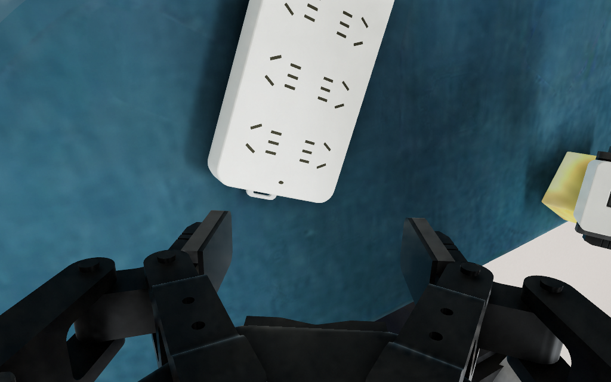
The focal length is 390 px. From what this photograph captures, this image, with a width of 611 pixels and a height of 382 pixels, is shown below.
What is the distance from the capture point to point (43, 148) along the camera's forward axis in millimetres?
219

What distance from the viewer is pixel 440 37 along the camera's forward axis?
0.33 m

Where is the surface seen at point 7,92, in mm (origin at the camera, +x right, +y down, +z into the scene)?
(-155, -51, 205)

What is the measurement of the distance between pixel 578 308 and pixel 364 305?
30.1cm

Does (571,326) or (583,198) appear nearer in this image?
(571,326)

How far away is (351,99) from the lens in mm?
273

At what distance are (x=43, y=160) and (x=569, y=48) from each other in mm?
494

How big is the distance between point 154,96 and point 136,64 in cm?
2.0

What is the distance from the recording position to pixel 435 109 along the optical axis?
353mm

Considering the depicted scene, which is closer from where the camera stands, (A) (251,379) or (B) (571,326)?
(A) (251,379)

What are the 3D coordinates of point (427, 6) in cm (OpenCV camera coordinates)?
(9.8, -14.8, 31.8)

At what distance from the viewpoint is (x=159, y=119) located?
0.799ft

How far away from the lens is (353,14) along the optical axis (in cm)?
25.5

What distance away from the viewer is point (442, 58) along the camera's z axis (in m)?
0.34

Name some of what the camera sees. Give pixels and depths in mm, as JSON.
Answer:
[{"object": "white power strip", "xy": [294, 145], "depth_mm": 261}]

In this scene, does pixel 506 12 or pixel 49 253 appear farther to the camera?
pixel 506 12

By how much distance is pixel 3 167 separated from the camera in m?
0.21

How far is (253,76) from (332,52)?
0.187ft
